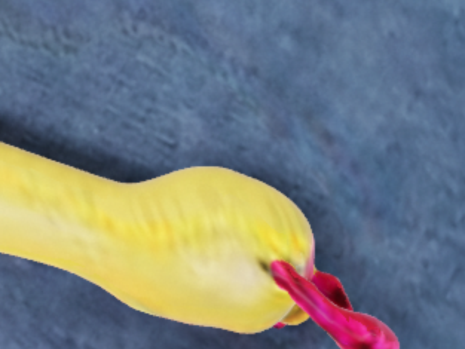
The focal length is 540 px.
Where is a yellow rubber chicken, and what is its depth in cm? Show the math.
Location: (20, 208)
Endpoints: (138, 310), (170, 172)
Apparent size = sqrt((170 - 138)**2 + (310 - 172)**2) = 142 px
Actual size ~ 3.3 cm
Depth = focal length * actual size / apparent size = 540 * 3.3 / 142 = 12.5 cm
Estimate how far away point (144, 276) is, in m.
0.119
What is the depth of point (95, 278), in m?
0.126
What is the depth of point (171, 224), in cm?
11.6
